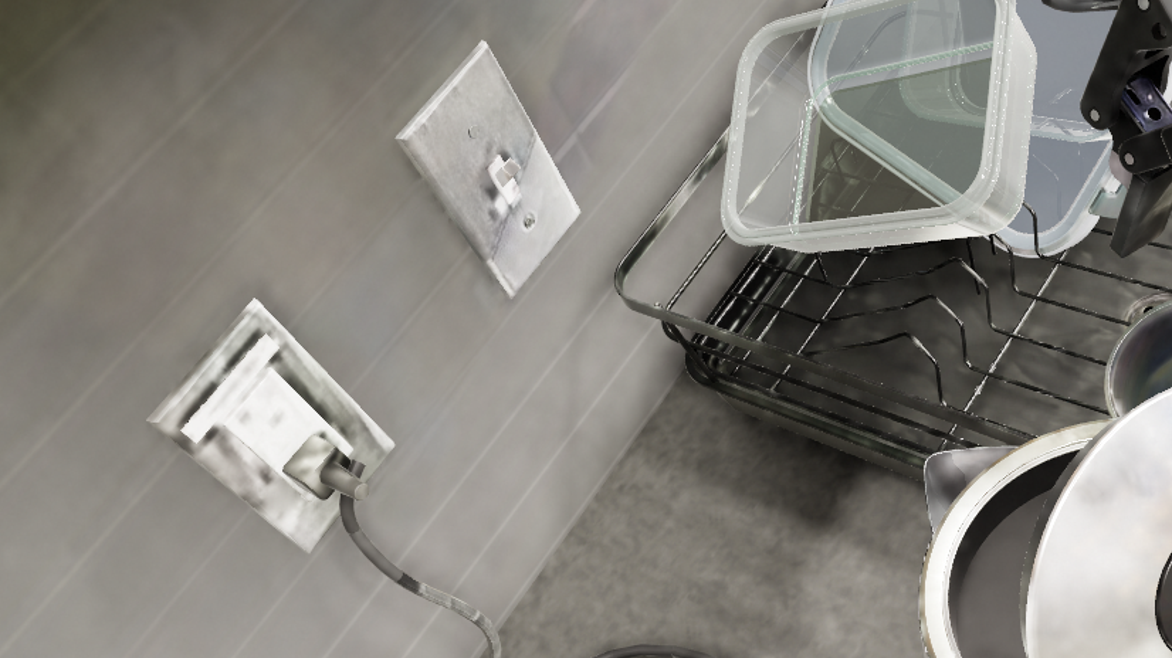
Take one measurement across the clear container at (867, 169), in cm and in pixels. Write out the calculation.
Real size ≈ 16.7 cm
Edge pixels: (730, 126), (1032, 96)
Size in the image = √((1032 − 730)² + (126 − 96)²) = 303 px
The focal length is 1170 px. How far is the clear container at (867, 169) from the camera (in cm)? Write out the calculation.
Depth = focal length × real size ÷ size in the image = 1170 × 16.7 ÷ 303 = 64.5 cm
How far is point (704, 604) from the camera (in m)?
0.656
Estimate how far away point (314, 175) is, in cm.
50.0
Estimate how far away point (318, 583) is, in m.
0.574
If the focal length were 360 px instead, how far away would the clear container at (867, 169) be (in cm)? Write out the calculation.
Depth = focal length × real size ÷ size in the image = 360 × 16.7 ÷ 303 = 19.8 cm
